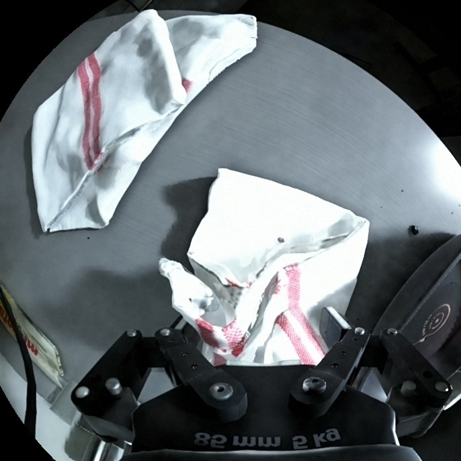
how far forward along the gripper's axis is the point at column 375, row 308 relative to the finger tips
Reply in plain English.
Close to 35 mm.

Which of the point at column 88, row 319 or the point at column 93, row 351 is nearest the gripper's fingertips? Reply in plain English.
That would be the point at column 88, row 319.

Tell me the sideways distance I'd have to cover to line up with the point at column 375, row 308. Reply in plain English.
Roughly 125 mm right for the point at column 375, row 308.

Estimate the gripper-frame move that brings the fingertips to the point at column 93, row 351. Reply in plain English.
Shift 273 mm left, 123 mm down and 56 mm forward.

